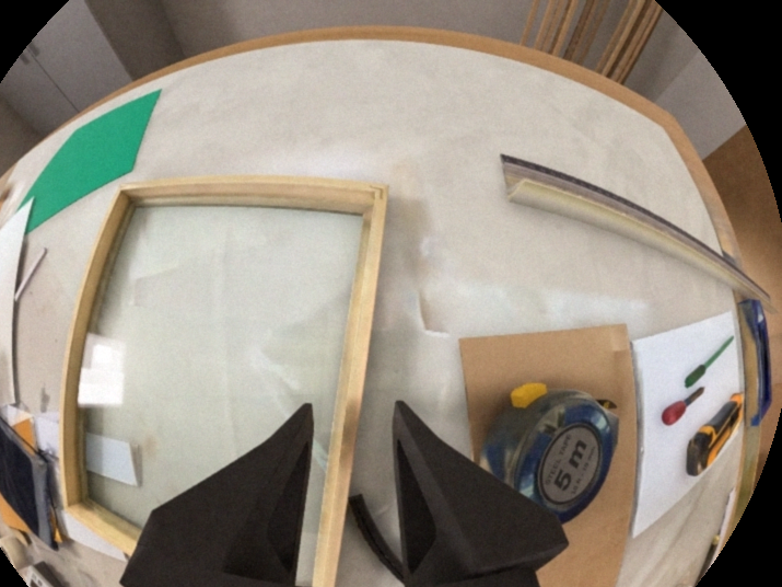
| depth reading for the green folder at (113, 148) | 17.5 centimeters. |
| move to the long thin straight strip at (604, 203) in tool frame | 19.4 centimeters right, then 9.2 centimeters up, then 10.2 centimeters forward. |
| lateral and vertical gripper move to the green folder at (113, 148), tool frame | 22.7 centimeters left, then 15.0 centimeters up. |
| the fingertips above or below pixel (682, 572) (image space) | Above. |
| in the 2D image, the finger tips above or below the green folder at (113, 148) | Below. |
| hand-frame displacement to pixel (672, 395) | 25.0 centimeters right, then 3.4 centimeters down, then 1.1 centimeters forward. |
